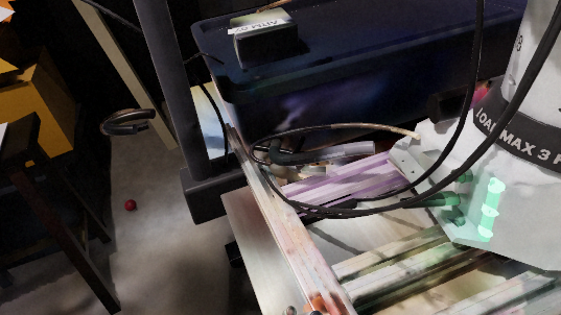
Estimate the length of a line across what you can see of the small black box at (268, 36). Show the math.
Real size ≈ 10.8 cm
Opposite edges: (234, 45), (297, 29)
Size in pixels = √((297 − 234)² + (45 − 29)²) = 65 px
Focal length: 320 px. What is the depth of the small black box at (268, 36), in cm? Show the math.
Depth = focal length × real size / size in pixels = 320 × 10.8 / 65 = 53.2 cm
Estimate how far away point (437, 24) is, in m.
0.54
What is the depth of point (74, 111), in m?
1.48
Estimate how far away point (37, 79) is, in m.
1.12
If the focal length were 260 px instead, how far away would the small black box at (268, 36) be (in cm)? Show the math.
Depth = focal length × real size / size in pixels = 260 × 10.8 / 65 = 43.2 cm
